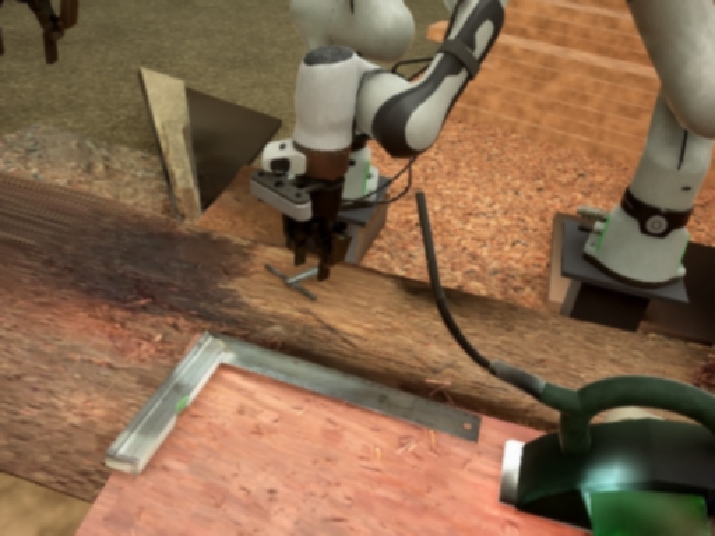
Question: How far away from the viewer does the spot at pixel x=97, y=529 sit?
Answer: 591 mm

Question: the spot at pixel x=273, y=356 further than 1000 mm from cam
True or false?
Answer: false

Question: What depth does the camera see the spot at pixel x=388, y=413 at?
Answer: 752 mm

Question: I wonder if the spot at pixel x=703, y=486 is further away from the camera than the spot at pixel x=453, y=426. True or false?
Answer: false

Question: How far from the camera would you say the spot at pixel x=609, y=451 is?
Answer: 650 mm

